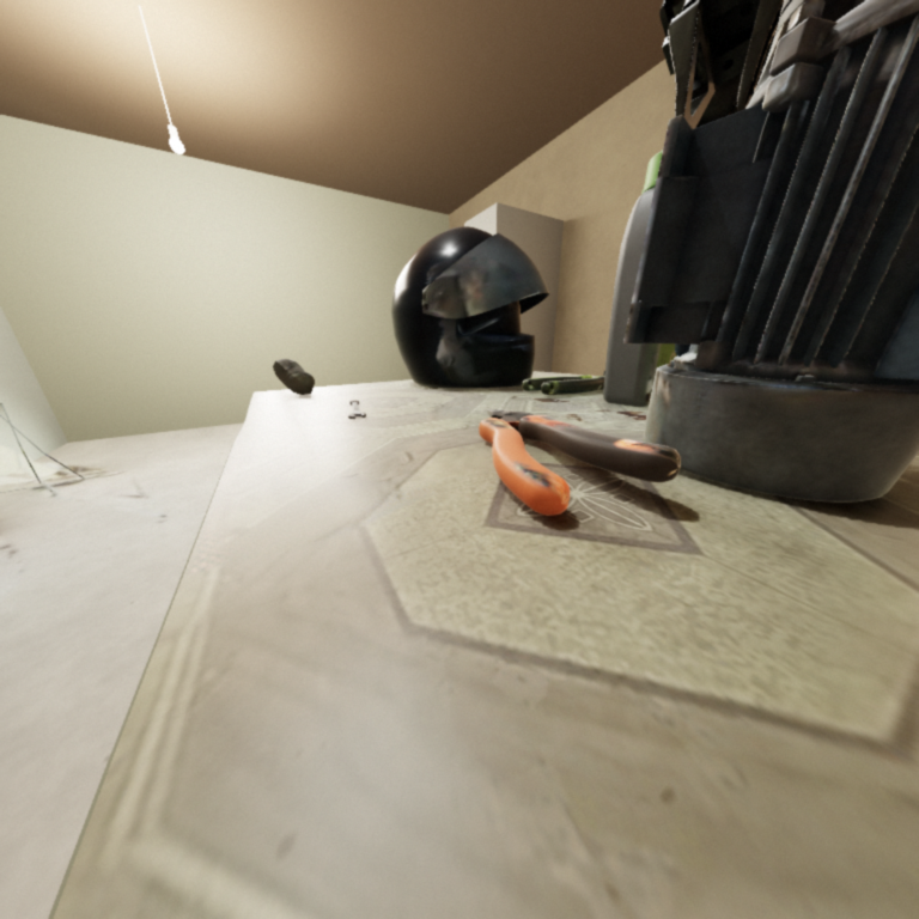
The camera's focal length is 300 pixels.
Give me the width of the dark motorcycle helmet seen at <488, 286>, please. (Unit: cm)
I'd put it at 29.4 centimetres.

The dark motorcycle helmet seen at <488, 286> or the orange handled pliers seen at <613, 450>: which one is nearer the camera?
The orange handled pliers is closest.

The orange handled pliers seen at <613, 450> is how far from the dark motorcycle helmet seen at <488, 286>? (Unit: cm)
roughly 42.8 centimetres

